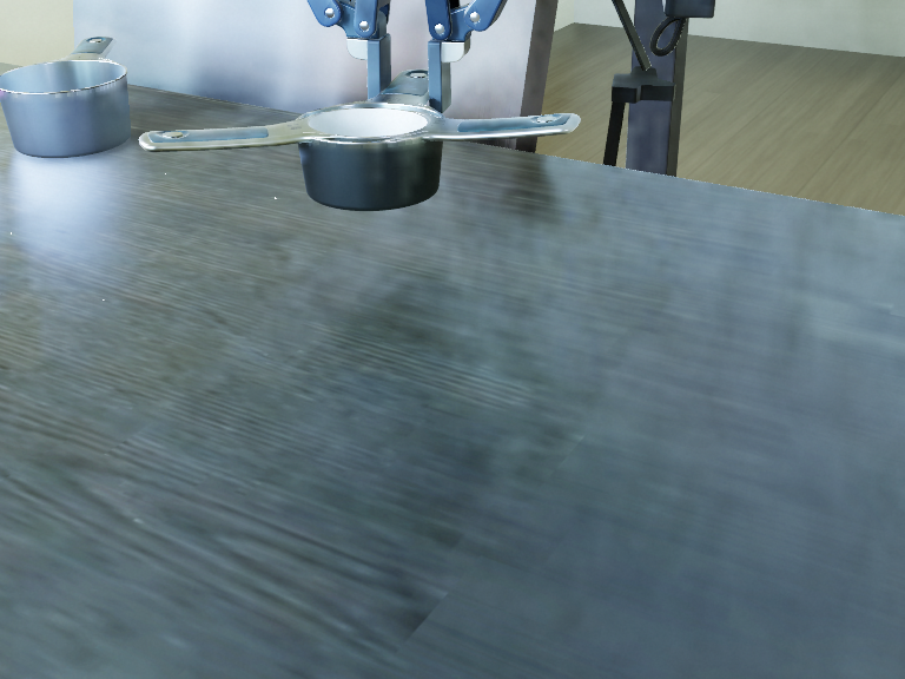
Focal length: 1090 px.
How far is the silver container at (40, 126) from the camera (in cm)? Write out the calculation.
Actual size ≈ 8.1 cm
Edges: (7, 121), (127, 84)
Size in pixels = sqrt((127 - 7)^2 + (121 - 84)^2) = 126 px
Depth = focal length * actual size / size in pixels = 1090 * 8.1 / 126 = 70.1 cm
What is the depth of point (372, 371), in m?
0.470
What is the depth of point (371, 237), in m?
0.600
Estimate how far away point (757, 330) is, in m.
0.496
